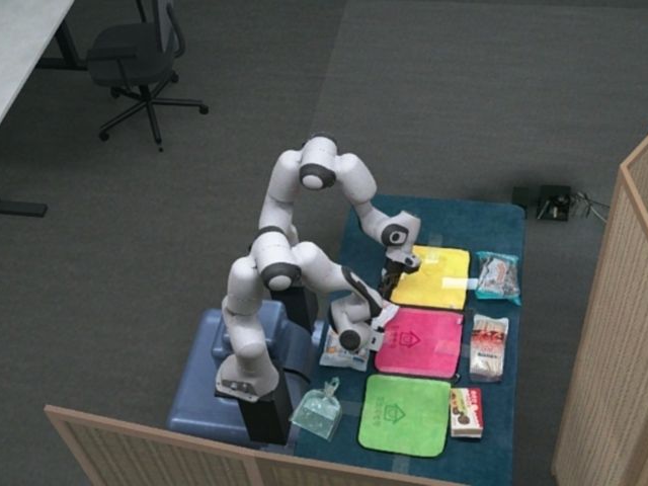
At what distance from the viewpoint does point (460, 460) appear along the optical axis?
2.88 meters

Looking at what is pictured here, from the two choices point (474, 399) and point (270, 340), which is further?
point (270, 340)

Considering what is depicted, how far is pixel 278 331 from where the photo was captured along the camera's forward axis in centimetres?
326.7

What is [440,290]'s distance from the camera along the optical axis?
130.61 inches

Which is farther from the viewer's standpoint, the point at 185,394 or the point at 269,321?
the point at 185,394

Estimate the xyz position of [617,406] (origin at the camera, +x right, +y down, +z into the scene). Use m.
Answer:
(0.853, 0.476, 2.590)

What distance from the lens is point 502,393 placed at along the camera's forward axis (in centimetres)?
302.4

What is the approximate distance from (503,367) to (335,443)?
645 millimetres

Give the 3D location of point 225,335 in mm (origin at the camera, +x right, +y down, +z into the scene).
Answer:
(-362, 339, 3249)

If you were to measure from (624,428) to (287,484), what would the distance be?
43.78 inches

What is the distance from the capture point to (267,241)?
8.693 ft

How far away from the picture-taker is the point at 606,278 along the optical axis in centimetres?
253.3

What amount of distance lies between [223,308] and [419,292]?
2.648ft

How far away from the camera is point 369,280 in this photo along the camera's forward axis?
3382 millimetres

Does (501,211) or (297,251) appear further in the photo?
(501,211)

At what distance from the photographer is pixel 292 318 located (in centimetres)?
358.5

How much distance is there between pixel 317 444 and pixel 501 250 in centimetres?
105.8
